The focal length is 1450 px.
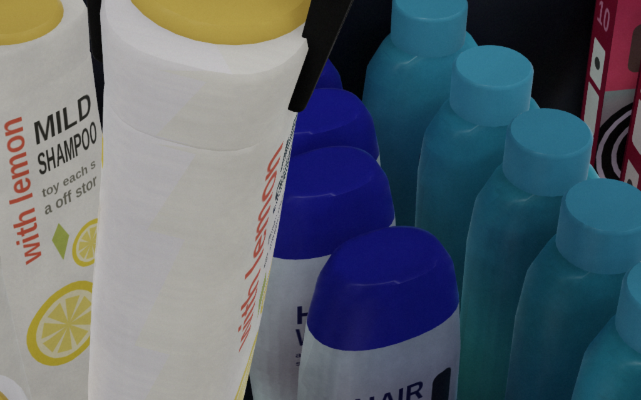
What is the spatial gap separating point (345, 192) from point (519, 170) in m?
0.072

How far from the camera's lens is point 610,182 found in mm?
559

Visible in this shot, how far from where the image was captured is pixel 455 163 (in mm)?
630

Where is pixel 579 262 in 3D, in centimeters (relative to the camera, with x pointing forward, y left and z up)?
(54.8, -9.8, -2.4)

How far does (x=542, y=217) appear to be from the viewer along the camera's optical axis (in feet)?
1.931

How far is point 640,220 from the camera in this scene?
540 mm

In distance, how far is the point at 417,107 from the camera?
67.7 centimetres

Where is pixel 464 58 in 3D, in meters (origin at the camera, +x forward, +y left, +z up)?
(0.629, -0.062, 0.061)

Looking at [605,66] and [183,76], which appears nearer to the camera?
[183,76]

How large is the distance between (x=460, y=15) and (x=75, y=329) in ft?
0.731

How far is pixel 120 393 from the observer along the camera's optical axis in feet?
1.210

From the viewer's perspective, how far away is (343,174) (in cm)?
57.9

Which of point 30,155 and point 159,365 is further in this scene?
point 30,155

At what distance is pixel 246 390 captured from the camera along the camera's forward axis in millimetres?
699

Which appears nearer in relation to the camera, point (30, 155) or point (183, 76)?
point (183, 76)

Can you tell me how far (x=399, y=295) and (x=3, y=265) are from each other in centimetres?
17.1

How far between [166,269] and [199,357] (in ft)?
0.107
